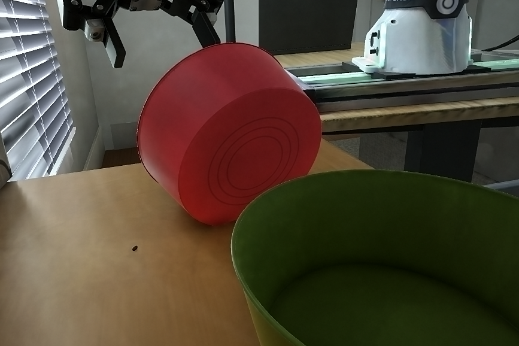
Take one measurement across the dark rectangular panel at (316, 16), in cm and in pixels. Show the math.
Actual span: about 35.8 cm
Edge pixels: (258, 21), (355, 13)
Span in pixels = sqrt((355 - 258)^2 + (21 - 13)^2) = 97 px
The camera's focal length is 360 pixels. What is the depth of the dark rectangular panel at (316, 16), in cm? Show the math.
Distance from the camera = focal length * actual span / span in pixels = 360 * 35.8 / 97 = 132.9 cm
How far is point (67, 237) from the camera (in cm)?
22.7
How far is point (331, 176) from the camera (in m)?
0.177
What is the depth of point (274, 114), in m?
0.199
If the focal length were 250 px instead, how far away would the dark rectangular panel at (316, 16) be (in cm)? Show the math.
Distance from the camera = focal length * actual span / span in pixels = 250 * 35.8 / 97 = 92.3 cm
